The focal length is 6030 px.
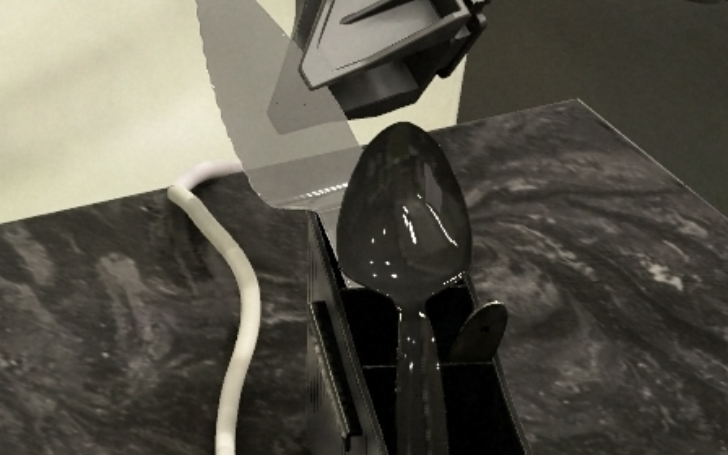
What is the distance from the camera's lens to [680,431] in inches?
105.41

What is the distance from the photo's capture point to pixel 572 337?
2760 millimetres

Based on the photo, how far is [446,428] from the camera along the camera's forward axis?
97.52 inches

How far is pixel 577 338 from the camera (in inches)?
108.60

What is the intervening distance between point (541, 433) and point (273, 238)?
23.1 cm

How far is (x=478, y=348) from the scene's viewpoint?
8.171 feet

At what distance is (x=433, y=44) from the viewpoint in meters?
2.664

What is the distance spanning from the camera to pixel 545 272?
9.252 ft

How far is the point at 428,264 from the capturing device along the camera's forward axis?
100.13 inches

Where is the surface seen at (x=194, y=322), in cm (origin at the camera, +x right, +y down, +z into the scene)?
(-7.8, 4.4, 277.4)

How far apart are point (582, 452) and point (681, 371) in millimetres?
91

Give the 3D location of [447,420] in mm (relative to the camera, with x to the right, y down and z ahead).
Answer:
(35, 80, 2505)

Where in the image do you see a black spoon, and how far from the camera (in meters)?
[384,233], 2.545 meters
